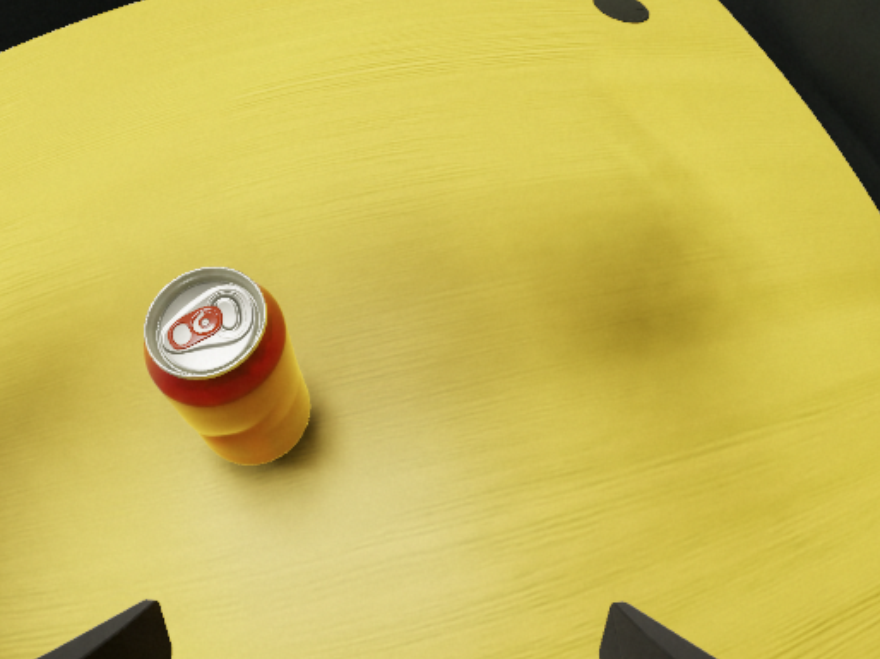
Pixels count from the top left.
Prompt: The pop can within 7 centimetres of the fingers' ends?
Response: Nope.

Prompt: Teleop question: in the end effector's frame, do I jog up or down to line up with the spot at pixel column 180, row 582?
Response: Down.

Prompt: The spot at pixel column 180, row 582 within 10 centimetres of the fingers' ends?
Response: Nope.

